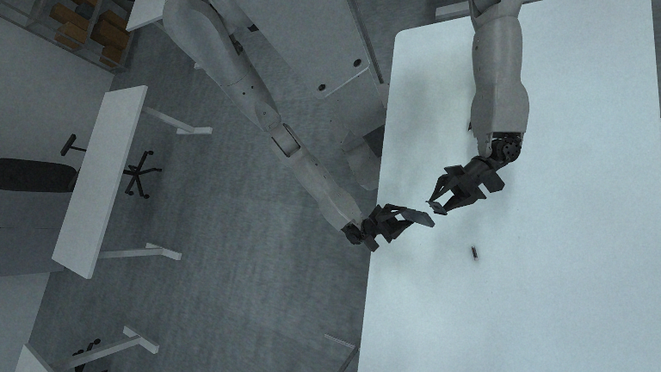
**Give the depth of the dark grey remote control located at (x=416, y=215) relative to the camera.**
Roughly 22.1 inches

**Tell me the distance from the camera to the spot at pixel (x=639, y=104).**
Roughly 24.4 inches

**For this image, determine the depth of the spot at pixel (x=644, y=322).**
Roughly 21.4 inches

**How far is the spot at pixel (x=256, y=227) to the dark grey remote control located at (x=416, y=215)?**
Roughly 70.2 inches

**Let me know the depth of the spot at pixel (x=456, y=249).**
Roughly 28.6 inches

